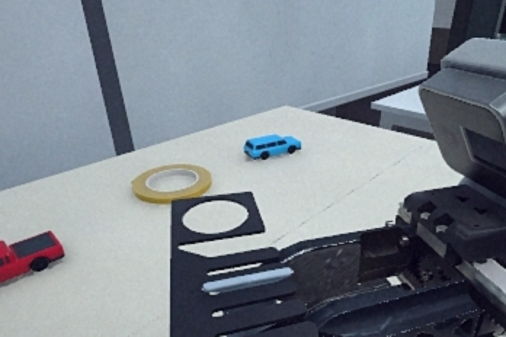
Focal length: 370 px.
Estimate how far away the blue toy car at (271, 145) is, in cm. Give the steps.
Physical size ~ 10.5 cm
Opposite edges: (244, 151), (299, 140)
Apparent size = sqrt((299 - 244)**2 + (151 - 140)**2) = 56 px
Depth = focal length * physical size / apparent size = 370 * 10.5 / 56 = 69.4 cm
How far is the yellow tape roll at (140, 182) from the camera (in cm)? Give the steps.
Physical size ~ 11.5 cm
Opposite edges: (134, 192), (210, 174)
Apparent size = sqrt((210 - 134)**2 + (192 - 174)**2) = 78 px
Depth = focal length * physical size / apparent size = 370 * 11.5 / 78 = 54.6 cm
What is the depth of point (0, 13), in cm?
58.7
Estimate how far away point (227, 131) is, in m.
0.81
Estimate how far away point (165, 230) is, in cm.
47.3
